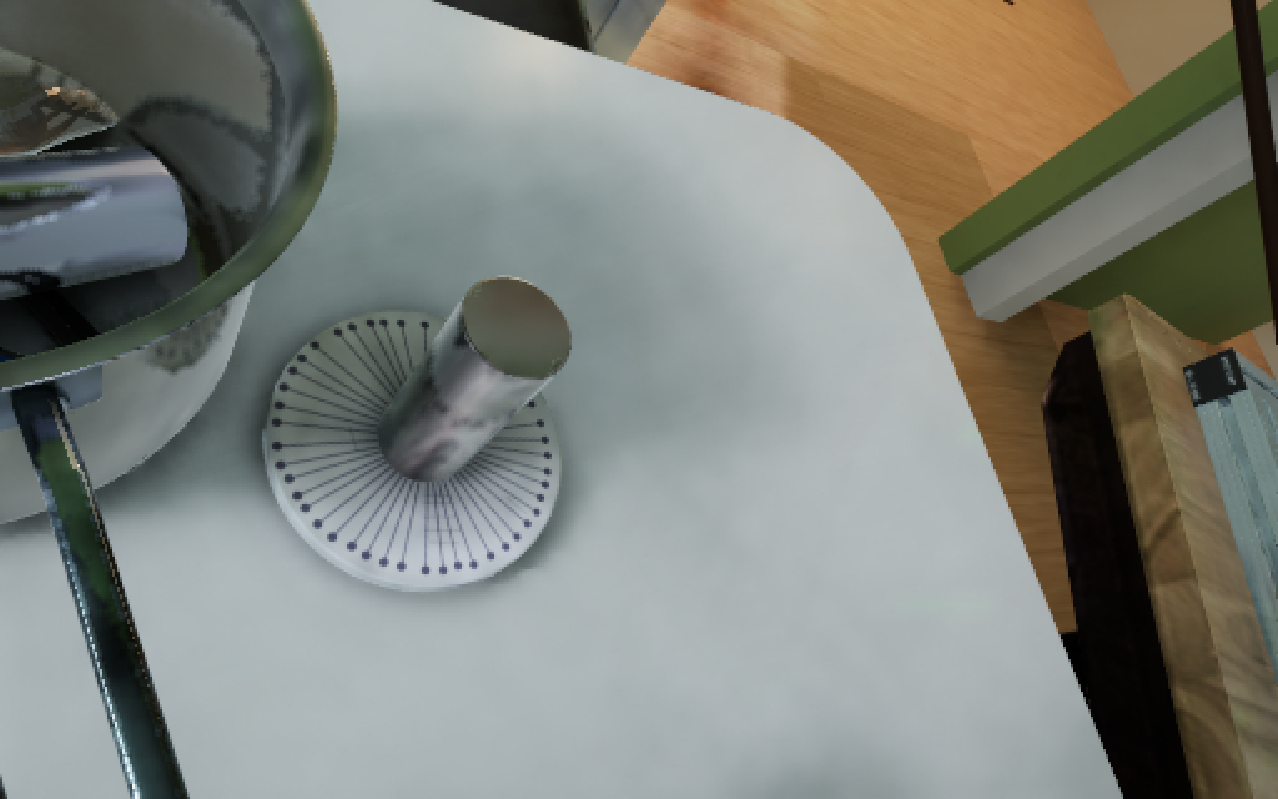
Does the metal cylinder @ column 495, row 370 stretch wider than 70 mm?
No.
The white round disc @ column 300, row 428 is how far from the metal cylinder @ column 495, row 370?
87 mm.
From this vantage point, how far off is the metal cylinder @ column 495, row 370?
201 mm.
